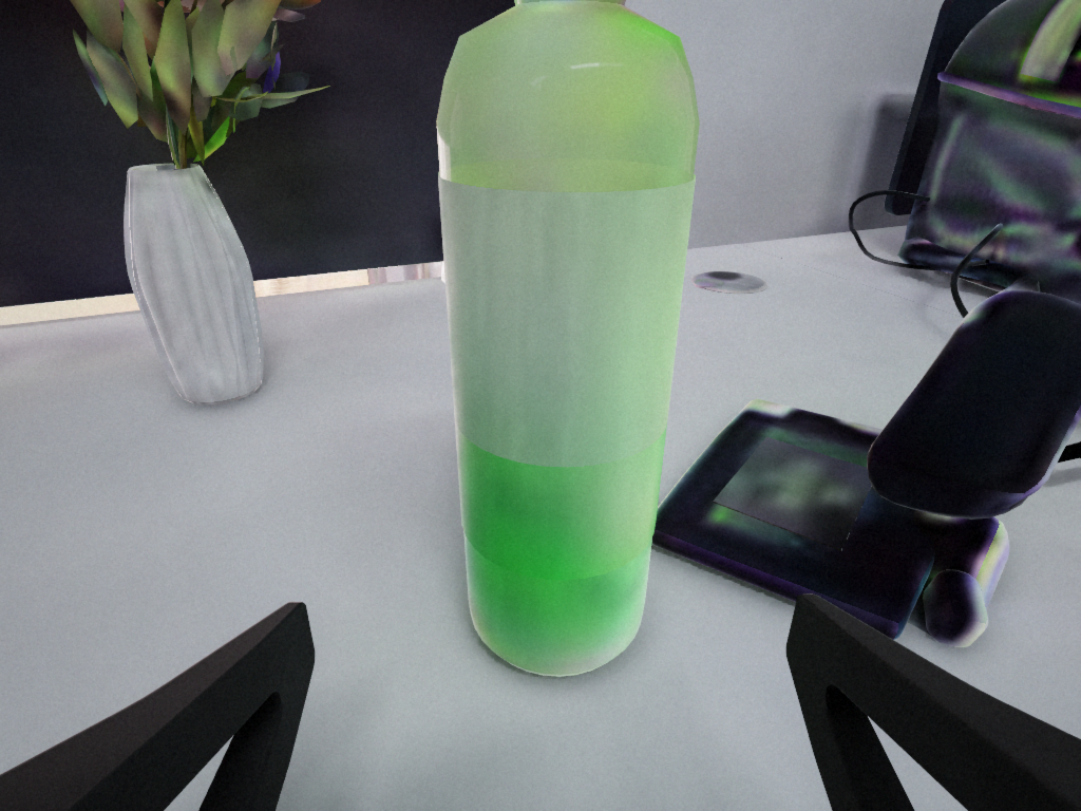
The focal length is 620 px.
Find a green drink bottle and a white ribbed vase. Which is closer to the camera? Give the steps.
Green drink bottle: at (535, 252), depth: about 13.1 cm
White ribbed vase: at (182, 253), depth: about 32.0 cm
Depths: 13.1 < 32.0
Closer: green drink bottle
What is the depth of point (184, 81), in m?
0.312
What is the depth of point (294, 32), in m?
0.451
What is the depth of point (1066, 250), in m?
0.495
